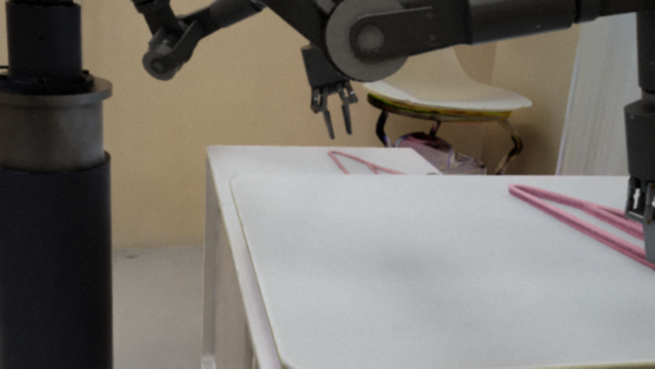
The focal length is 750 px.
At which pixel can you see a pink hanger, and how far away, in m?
(336,160), 1.677 m

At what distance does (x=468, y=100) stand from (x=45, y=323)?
162.6 cm

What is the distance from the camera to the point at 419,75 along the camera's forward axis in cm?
268.0

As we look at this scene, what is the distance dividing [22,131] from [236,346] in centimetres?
58.0

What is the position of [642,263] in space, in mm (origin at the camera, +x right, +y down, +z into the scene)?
(397, 100, 953)

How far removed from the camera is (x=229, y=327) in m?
1.54

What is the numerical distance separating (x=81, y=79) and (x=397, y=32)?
2.016ft

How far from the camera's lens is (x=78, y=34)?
42.61 inches

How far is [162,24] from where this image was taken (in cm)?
157.3

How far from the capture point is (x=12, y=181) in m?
1.06

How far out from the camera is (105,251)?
1171 millimetres

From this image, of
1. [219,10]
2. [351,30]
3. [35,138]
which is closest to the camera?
[351,30]

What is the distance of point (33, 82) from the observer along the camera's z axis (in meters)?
1.05

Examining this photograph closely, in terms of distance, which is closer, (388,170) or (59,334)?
(59,334)

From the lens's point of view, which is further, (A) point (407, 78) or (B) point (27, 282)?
(A) point (407, 78)

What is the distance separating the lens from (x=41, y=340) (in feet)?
3.73

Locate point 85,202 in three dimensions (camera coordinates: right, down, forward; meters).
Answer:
(-0.355, 0.026, 1.106)

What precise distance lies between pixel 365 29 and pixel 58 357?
787 millimetres
